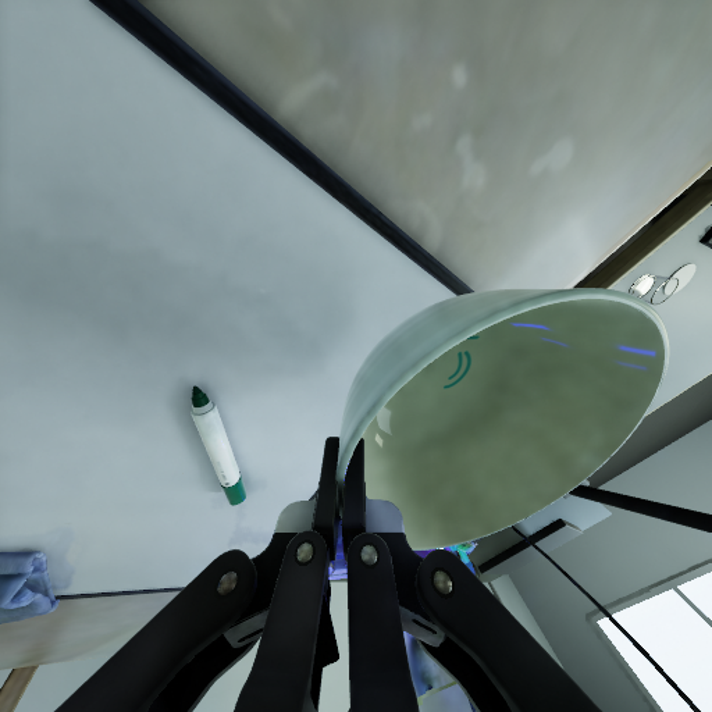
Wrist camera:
[INFO] the surface at <248, 536> depth (from camera): 31.4 centimetres
[INFO] the white marker near <200, 412> depth (from camera): 17.8 centimetres
[INFO] the light green bowl near <456, 454> depth (from camera): 16.9 centimetres
[INFO] the surface at <198, 184> depth (from camera): 12.2 centimetres
[INFO] the surface at <36, 645> depth (from camera): 36.9 centimetres
